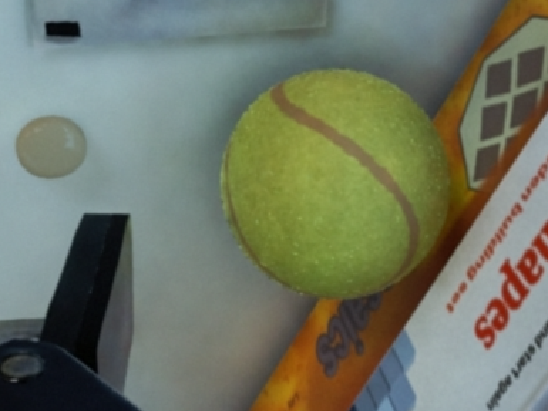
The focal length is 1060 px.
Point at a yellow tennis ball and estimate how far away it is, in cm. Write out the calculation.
Location: (319, 178)
Opposite edges: (283, 81), (387, 287)
Size in the image = √((387 − 283)² + (287 − 81)²) = 231 px
Real size ≈ 6.1 cm
Depth = focal length × real size / size in the image = 1060 × 6.1 / 231 = 28.0 cm
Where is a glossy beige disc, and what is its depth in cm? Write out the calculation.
Location: (43, 138)
Opposite edges: (16, 147), (86, 147)
Size in the image = 86 − 16 = 70 px
Real size ≈ 1.9 cm
Depth = focal length × real size / size in the image = 1060 × 1.9 / 70 = 28.8 cm
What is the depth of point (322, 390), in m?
0.339
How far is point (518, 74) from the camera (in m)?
0.296
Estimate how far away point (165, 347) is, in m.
0.354
